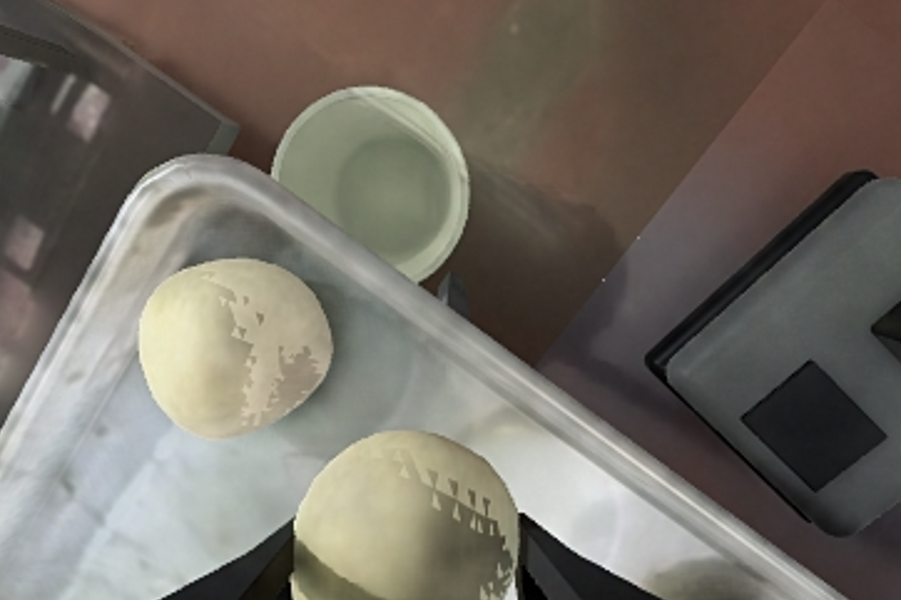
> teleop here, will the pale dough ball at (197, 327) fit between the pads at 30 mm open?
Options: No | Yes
No
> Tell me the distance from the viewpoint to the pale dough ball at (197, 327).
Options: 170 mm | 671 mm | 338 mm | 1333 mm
170 mm
